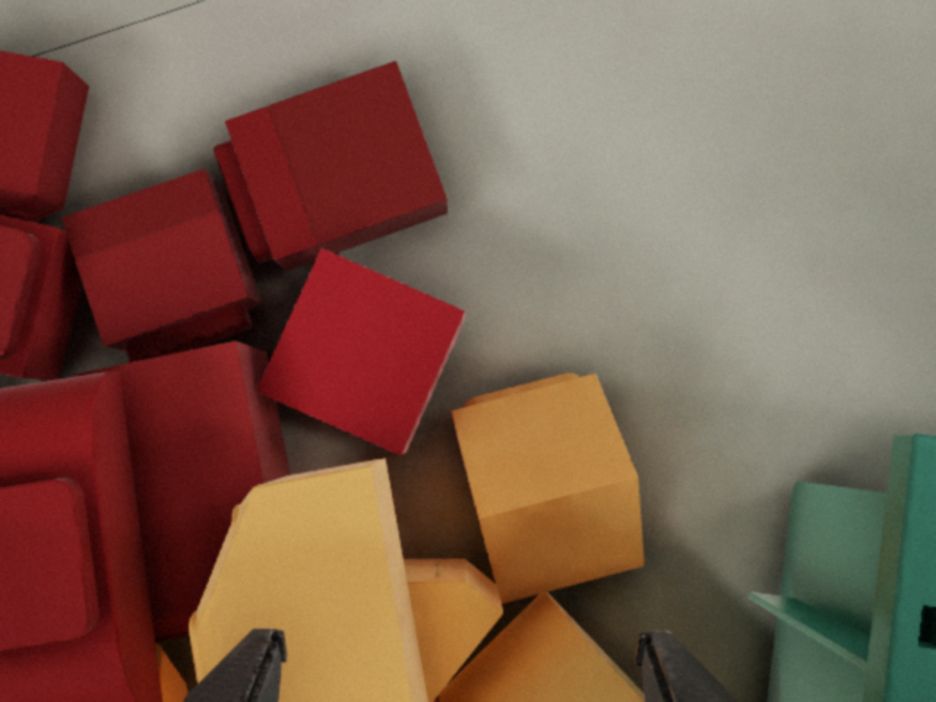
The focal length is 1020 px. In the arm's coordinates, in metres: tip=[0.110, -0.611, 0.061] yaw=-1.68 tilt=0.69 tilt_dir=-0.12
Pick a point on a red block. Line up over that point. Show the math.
Red block: pixel (335, 183)
Where the gripper would land: (460, 538)
Offset right in the image ≈ -0.025 m
Offset up in the image ≈ 0.076 m
Image right, in the arm's axes = (cos(yaw), sin(yaw)) = (cos(-1.68), sin(-1.68)) = (-0.109, -0.994)
Image up, in the arm's axes = (-sin(yaw), cos(yaw)) = (0.994, -0.109)
Move = offset right * image right + offset up * image up = -0.025 * (-0.109, -0.994) + 0.076 * (0.994, -0.109) = (0.078, 0.017) m
Target = tip + move = (0.110, -0.611) + (0.078, 0.017) = (0.188, -0.594) m
Length of the move = sqrt(0.078^2 + 0.017^2) = 0.080 m
Lined up before moving (within 0.02 m)? 0.080 >= 0.02, so no
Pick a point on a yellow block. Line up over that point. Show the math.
Yellow block: pixel (536, 448)
Where the gripper would land: (460, 538)
Offset right in the image ≈ 0.016 m
Offset up in the image ≈ 0.021 m
Image right, in the arm's axes = (cos(yaw), sin(yaw)) = (cos(-1.68), sin(-1.68)) = (-0.109, -0.994)
Image up, in the arm's axes = (-sin(yaw), cos(yaw)) = (0.994, -0.109)
Move = offset right * image right + offset up * image up = 0.016 * (-0.109, -0.994) + 0.021 * (0.994, -0.109) = (0.019, -0.018) m
Target = tip + move = (0.110, -0.611) + (0.019, -0.018) = (0.129, -0.629) m
Length of the move = sqrt(0.019^2 + (-0.018)^2) = 0.026 m
Lined up before moving (within 0.02 m)? 0.026 >= 0.02, so no
